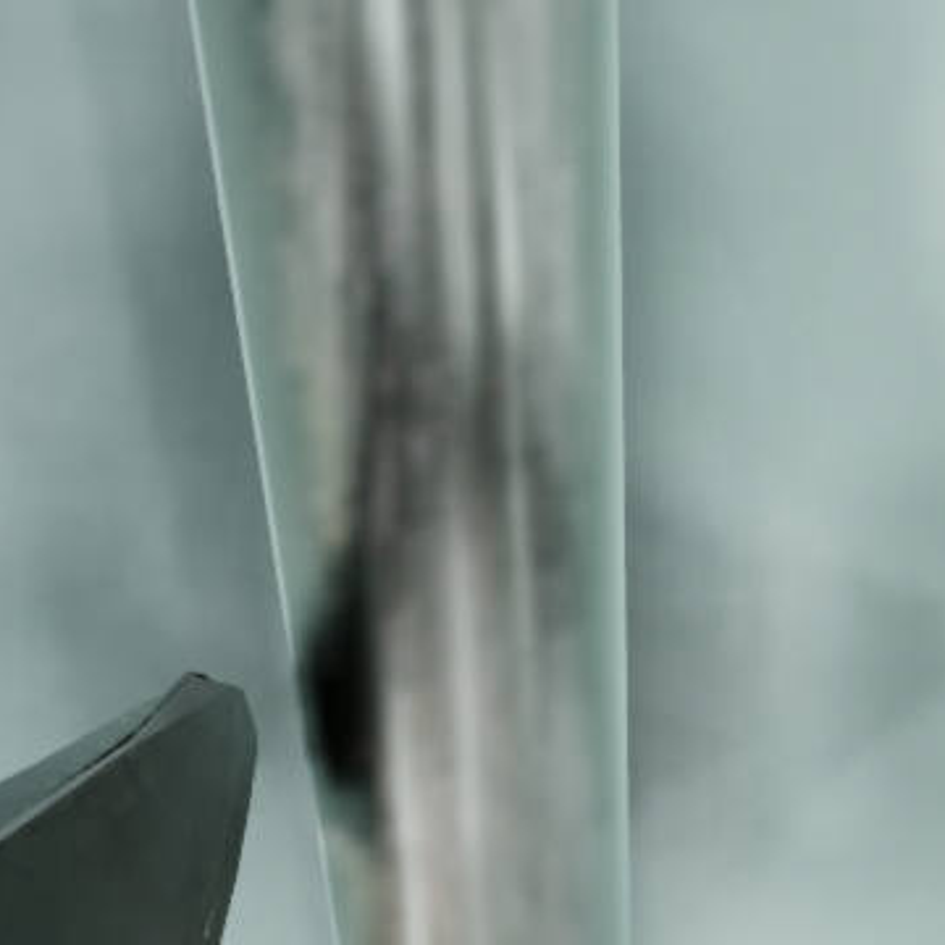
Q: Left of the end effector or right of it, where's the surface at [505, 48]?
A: Left, that's it.
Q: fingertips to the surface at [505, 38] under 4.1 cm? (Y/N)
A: N
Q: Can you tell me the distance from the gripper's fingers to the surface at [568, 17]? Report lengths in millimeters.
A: Looks like 65 mm.
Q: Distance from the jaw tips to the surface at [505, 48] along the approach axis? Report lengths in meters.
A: Approximately 0.006 m.
